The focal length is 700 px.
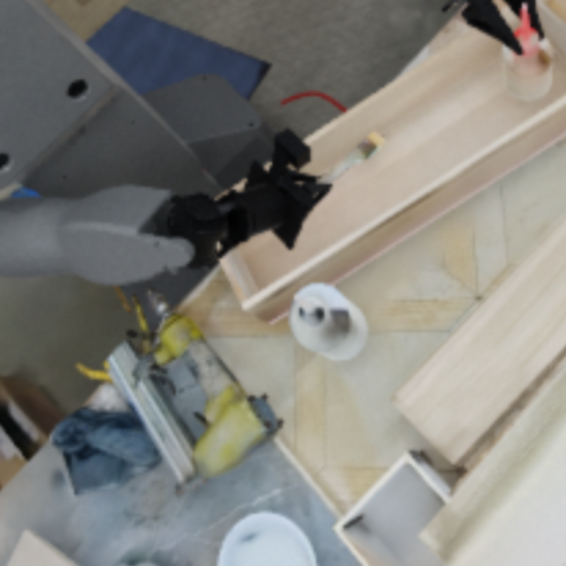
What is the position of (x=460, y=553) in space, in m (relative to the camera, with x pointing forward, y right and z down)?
(0.622, 0.143, 0.212)

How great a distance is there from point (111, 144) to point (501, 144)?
512mm

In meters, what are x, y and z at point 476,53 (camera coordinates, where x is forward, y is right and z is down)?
(0.915, 0.264, -0.315)

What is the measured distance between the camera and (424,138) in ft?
3.16

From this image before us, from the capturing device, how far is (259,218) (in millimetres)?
823

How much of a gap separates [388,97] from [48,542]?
29.21 inches

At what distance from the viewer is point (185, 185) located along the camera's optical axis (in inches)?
44.04

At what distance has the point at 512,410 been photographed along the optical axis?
0.82 metres

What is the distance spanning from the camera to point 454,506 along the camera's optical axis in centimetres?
63.1

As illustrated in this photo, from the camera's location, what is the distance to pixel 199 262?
792 millimetres

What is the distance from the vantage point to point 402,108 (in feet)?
3.11

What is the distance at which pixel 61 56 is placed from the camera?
0.70m

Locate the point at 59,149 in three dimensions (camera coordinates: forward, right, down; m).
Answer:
(0.882, -0.292, -0.177)

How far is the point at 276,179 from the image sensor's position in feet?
2.71
